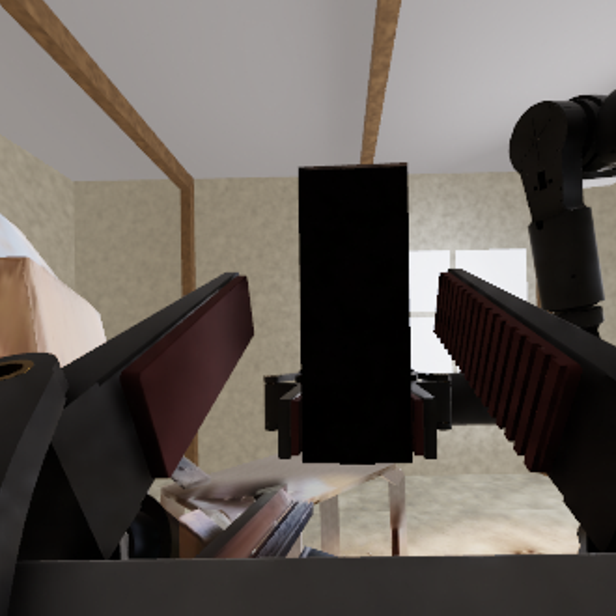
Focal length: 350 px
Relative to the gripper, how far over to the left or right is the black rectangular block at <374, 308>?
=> right 0.5 inches
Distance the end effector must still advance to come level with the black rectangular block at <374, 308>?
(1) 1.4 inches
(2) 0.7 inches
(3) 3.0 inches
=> 2
